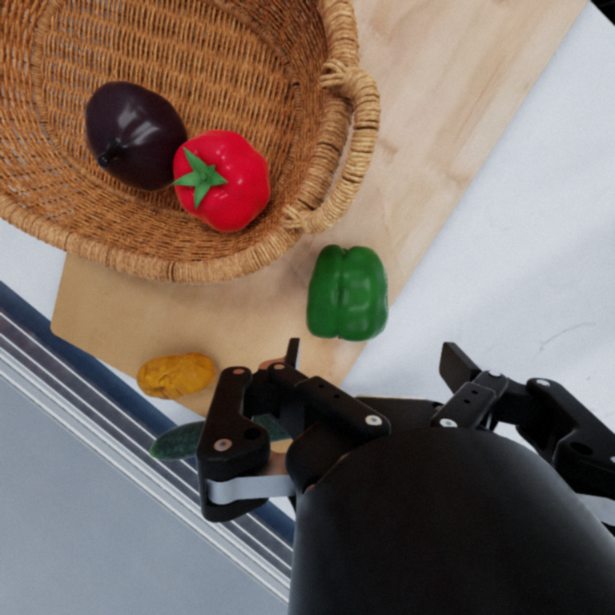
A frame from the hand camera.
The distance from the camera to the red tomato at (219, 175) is 247 mm.
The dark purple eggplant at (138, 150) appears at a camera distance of 259 mm.
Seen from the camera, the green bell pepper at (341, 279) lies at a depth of 266 mm.
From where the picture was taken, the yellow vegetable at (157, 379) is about 349 mm away.
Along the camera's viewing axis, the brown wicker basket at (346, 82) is 195 mm out.
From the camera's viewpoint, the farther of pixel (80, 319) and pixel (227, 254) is pixel (80, 319).
